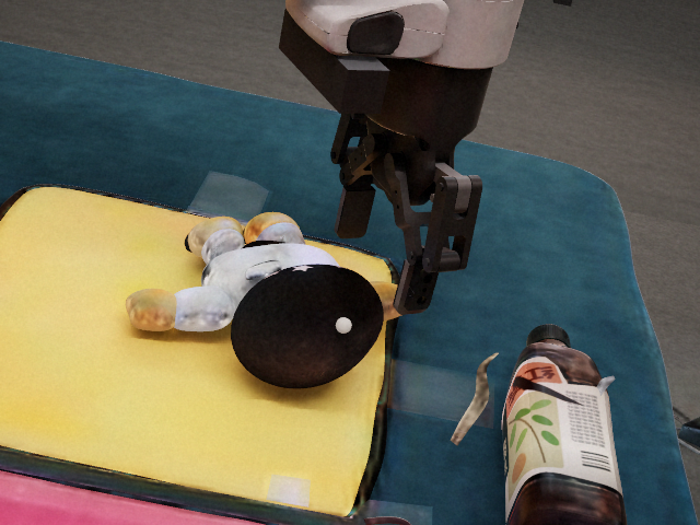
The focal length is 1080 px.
Input: Say the depth of the spot at pixel (95,78). Tell me briefly.
Output: Its depth is about 1021 mm.
Input: Say the depth of the dark brown bottle located at (566,481). Tell me briefly.
Output: Its depth is about 552 mm.
Input: Say the depth of the spot at pixel (319,233). Tell me briefly.
Output: Its depth is about 842 mm.
